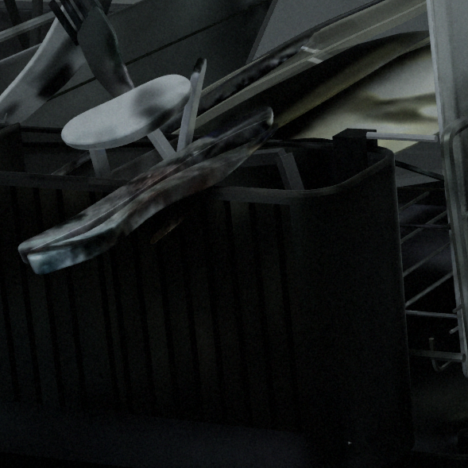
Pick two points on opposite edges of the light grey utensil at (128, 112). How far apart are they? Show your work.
Physical span ≈ 4.1 cm
Opposite edges: (85, 150), (173, 74)
Span in the image = √((173 − 85)² + (150 − 74)²) = 116 px
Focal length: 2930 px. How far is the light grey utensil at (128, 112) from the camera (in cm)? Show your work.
Distance from the camera = focal length × physical span / span in the image = 2930 × 4.1 / 116 = 103.6 cm
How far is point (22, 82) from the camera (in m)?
1.137
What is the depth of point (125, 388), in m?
1.065
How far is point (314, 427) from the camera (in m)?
1.032
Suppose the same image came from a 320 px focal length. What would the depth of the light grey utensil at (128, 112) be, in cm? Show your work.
Distance from the camera = focal length × physical span / span in the image = 320 × 4.1 / 116 = 11.3 cm
